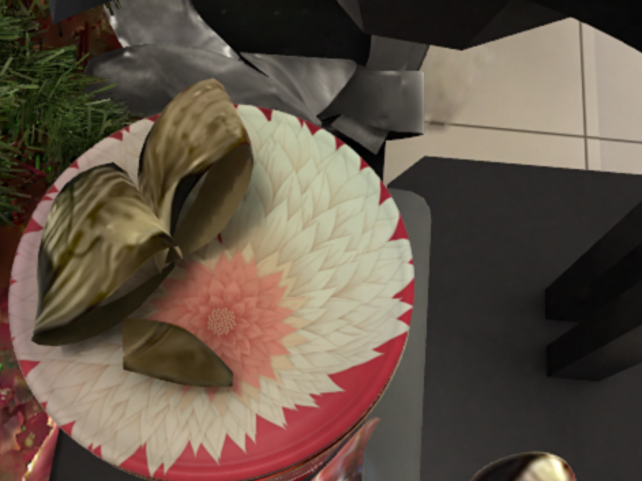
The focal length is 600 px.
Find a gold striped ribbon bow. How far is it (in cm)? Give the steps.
Position in the image: (195, 136)
Endpoints: (47, 217), (217, 233)
Apparent size = sqrt((217 - 47)^2 + (233 - 217)^2) = 171 px
Real size: about 6.0 cm
Distance from the camera = focal length * real size / apparent size = 600 * 6.0 / 171 = 21.1 cm
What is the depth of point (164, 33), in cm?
43.4
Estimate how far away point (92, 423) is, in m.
0.221
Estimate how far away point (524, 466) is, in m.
0.138
